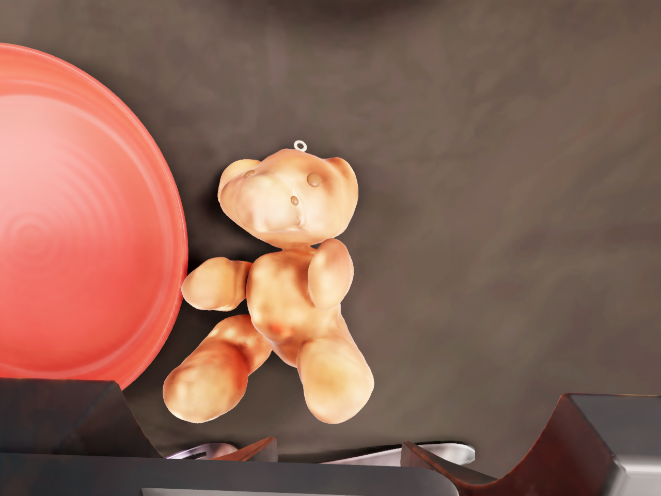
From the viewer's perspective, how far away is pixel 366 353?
21.5 centimetres

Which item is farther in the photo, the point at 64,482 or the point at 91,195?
the point at 91,195

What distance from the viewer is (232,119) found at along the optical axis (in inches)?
7.96

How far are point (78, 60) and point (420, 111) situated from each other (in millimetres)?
173

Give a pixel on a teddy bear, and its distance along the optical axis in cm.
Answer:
[288, 180], 16.0 cm

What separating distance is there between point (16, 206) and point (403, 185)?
20.2cm

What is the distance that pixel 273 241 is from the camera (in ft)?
0.578

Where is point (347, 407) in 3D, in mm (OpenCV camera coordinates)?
(6, 59, 148)

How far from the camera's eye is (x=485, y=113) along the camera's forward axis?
19.5cm

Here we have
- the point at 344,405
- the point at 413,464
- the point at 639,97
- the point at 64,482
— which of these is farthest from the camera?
the point at 639,97

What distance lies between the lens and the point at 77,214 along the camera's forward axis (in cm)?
20.9

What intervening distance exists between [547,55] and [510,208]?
2.90 inches

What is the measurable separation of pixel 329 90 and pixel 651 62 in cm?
15.2

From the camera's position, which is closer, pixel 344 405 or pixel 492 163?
pixel 344 405

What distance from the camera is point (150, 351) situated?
20.4cm

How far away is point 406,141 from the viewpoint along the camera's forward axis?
19.9 cm

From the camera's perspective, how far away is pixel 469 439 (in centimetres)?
21.8

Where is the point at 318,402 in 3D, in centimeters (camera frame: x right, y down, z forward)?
(-0.4, 5.6, 14.7)
